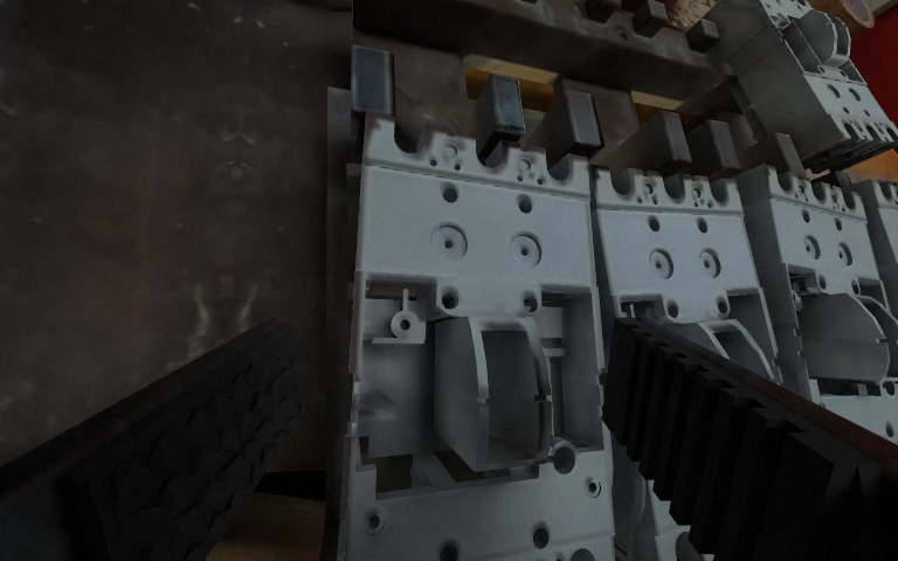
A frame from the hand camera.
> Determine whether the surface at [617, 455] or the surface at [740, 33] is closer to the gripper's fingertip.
The surface at [617, 455]
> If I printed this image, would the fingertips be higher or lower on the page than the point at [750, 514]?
Higher
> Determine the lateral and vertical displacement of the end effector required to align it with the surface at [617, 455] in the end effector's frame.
Right: 0.053 m and down: 0.045 m
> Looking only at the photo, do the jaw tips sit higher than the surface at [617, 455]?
Yes
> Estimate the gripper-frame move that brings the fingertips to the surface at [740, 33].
Right: 0.195 m, up: 0.149 m and forward: 0.184 m
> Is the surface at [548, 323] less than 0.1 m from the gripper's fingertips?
Yes
